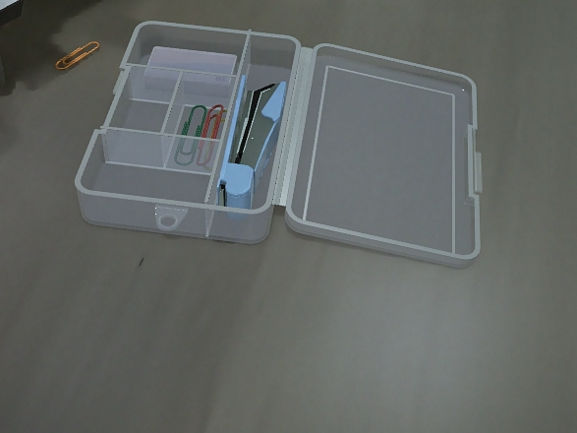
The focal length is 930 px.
1. What's the z-distance of the point at column 569, row 86 from the camera in cm? Return JSON.
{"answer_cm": 55.7}
2. What's the z-distance of the light blue stapler near column 260, row 108 from the camera in cm? Return JSON.
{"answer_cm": 50.1}
3. What's the z-distance of the clear plastic compartment box near column 397, row 164 from the camera in cm? Return JSON.
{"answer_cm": 49.4}
4. What's the z-distance of the point at column 520, row 348 from the camera in cm? Return JSON.
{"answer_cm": 42.5}
5. What's the z-distance of the red paper clip near column 205, row 130 from the camera in cm? Return JSON.
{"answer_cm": 50.9}
